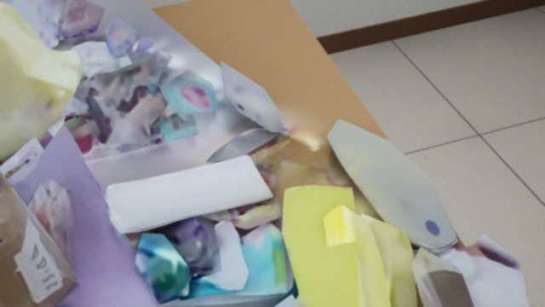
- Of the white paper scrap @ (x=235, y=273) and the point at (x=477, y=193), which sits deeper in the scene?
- The point at (x=477, y=193)
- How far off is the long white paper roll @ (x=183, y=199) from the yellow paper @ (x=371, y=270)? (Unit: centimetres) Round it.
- 19 centimetres
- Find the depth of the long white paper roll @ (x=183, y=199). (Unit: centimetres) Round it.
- 57 centimetres
